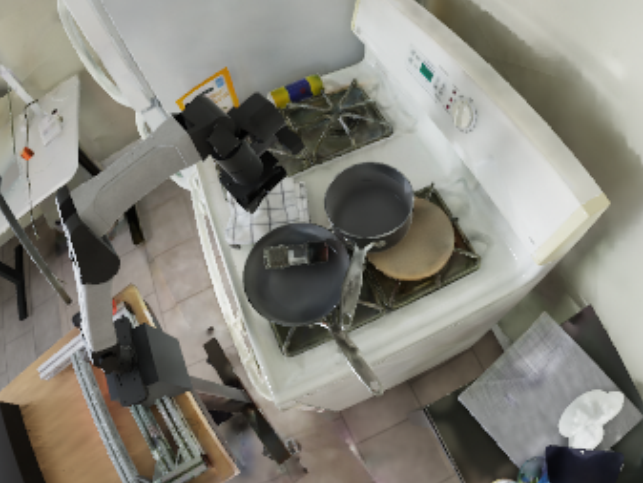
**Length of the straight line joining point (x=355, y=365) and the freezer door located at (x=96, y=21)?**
883mm

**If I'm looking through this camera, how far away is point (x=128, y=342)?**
779mm

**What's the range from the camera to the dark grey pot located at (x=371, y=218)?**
783mm

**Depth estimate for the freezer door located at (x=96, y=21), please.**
678mm

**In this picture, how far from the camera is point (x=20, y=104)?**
1622mm

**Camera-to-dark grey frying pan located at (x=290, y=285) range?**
754mm

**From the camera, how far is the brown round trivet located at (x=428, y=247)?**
738mm

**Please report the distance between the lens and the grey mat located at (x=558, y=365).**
776mm

